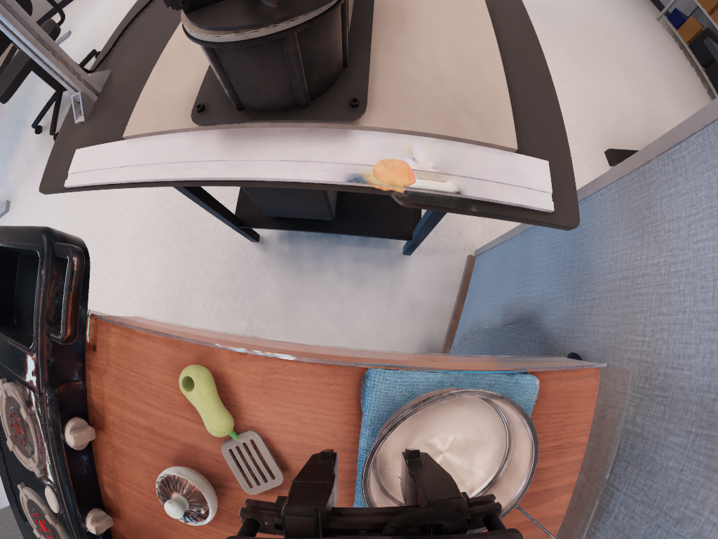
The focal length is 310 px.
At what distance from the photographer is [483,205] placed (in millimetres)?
194

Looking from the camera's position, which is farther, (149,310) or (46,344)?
(149,310)

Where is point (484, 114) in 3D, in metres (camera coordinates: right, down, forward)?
(0.091, -0.114, 0.194)

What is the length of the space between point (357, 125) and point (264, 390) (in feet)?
0.590

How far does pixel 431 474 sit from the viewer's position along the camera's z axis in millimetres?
105

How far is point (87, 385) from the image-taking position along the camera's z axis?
170mm

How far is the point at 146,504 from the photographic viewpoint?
0.156 meters

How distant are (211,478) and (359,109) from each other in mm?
265

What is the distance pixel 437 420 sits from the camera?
158 mm

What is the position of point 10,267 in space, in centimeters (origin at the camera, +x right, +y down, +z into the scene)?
(-33.7, -0.2, 16.1)

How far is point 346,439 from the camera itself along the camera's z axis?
16.8cm

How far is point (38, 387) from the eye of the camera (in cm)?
12.5

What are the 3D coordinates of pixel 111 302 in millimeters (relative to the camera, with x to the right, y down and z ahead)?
(-923, 124, 893)

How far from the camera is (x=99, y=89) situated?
0.704 feet

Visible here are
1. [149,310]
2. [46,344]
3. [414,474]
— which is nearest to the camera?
[414,474]

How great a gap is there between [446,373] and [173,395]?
177 millimetres

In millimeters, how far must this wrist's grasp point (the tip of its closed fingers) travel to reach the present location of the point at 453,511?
63

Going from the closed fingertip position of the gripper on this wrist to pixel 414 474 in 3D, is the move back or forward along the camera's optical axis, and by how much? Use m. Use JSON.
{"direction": "back", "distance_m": 0.025}

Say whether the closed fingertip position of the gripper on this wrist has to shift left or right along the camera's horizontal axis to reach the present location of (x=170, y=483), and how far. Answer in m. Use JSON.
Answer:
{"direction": "left", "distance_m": 0.125}

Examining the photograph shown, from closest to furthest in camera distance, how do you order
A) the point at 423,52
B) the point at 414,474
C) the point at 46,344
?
the point at 414,474
the point at 46,344
the point at 423,52

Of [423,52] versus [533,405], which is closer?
[533,405]

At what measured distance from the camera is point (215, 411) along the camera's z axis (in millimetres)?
154

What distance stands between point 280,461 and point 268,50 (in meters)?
0.234

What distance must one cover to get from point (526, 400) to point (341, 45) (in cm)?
24.8

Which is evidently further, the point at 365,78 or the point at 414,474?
the point at 365,78

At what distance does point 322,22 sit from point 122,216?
3.988 feet

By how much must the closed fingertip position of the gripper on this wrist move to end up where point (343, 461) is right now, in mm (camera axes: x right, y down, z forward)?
(-15, 18, 34)
